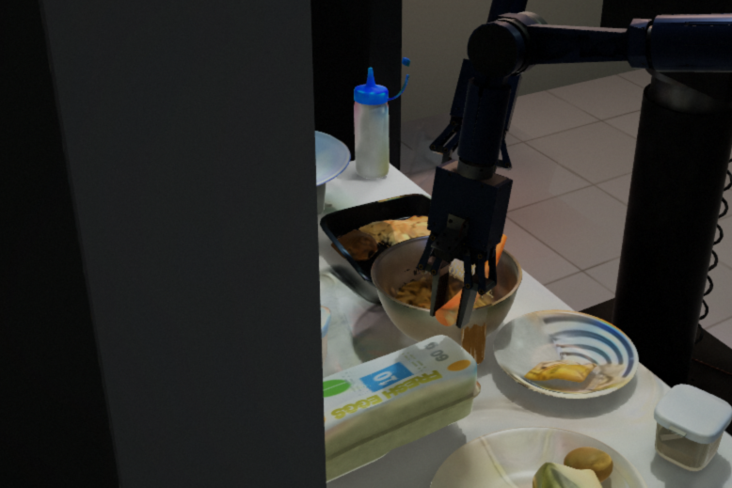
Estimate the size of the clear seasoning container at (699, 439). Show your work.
True size: about 9.6 cm
Edge pixels: (670, 461), (703, 391)
Size in pixels = sqrt((703 - 670)^2 + (461 - 391)^2) = 77 px
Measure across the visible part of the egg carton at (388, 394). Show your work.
True size: about 10.7 cm
Edge pixels: (373, 360), (410, 441)
Size in pixels = sqrt((410 - 373)^2 + (441 - 360)^2) = 89 px
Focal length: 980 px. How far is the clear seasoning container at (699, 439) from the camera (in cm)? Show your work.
Distance from the camera = focal length * true size / size in pixels = 980 * 9.6 / 77 = 122.2 cm
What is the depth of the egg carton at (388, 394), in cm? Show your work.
Distance from the camera = focal length * true size / size in pixels = 980 * 10.7 / 89 = 117.8 cm
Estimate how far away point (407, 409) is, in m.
1.146
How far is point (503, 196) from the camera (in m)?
1.117
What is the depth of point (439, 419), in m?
1.183
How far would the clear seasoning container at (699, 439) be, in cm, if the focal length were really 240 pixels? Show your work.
Distance from the camera = focal length * true size / size in pixels = 240 * 9.6 / 77 = 29.9 cm
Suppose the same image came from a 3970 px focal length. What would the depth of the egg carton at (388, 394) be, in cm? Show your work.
Distance from the camera = focal length * true size / size in pixels = 3970 * 10.7 / 89 = 477.3 cm
